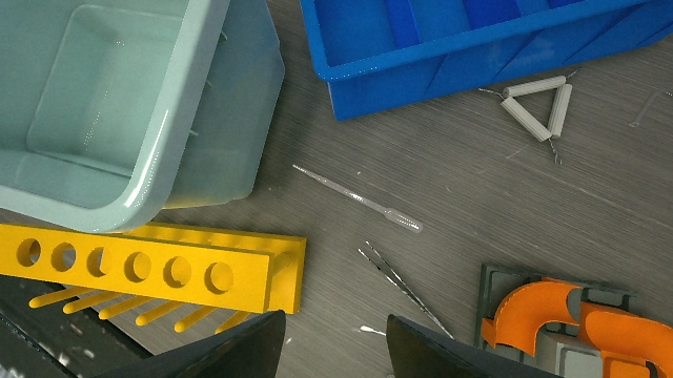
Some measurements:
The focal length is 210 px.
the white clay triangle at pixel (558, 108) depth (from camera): 214 mm
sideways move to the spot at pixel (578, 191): right by 243 mm
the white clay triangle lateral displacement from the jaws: right by 224 mm
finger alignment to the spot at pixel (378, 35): right by 49 mm / up by 155 mm
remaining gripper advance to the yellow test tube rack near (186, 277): 119 mm
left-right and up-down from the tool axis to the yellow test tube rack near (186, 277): left by 161 mm / down by 96 mm
